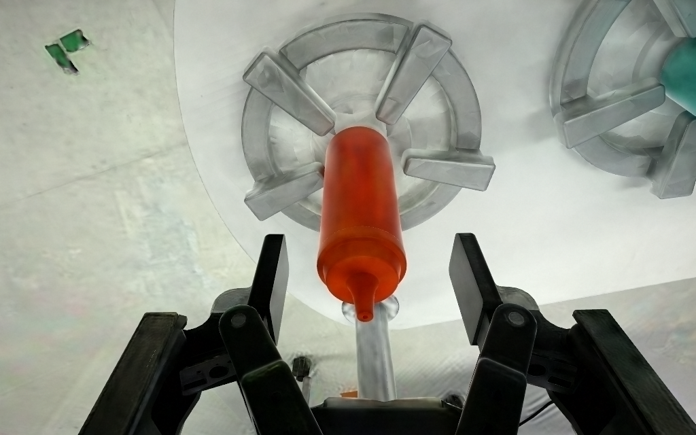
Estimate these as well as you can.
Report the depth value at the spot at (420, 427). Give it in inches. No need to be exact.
4 inches

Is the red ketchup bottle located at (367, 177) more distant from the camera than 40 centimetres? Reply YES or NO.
NO

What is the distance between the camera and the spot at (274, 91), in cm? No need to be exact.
19 centimetres

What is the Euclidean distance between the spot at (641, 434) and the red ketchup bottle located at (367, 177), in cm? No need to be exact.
12 centimetres

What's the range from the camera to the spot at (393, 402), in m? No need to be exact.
0.10 metres

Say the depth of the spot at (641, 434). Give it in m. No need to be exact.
0.09 metres

